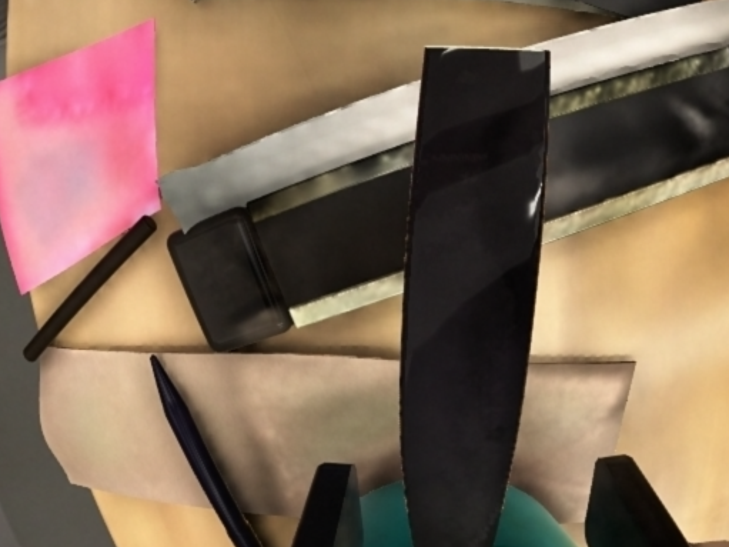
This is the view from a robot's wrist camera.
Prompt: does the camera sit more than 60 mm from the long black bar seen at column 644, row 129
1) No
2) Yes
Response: 2)

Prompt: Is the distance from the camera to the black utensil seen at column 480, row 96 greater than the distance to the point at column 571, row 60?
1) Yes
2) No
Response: 2)

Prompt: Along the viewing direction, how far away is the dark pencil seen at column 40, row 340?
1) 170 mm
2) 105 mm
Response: 1)

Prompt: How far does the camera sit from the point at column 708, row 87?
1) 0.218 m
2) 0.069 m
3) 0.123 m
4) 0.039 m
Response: 3)

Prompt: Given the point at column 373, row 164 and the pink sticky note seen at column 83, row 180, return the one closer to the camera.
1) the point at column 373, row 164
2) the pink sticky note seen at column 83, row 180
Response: 1)

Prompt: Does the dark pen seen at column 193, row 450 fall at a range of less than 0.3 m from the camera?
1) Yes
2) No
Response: 1)

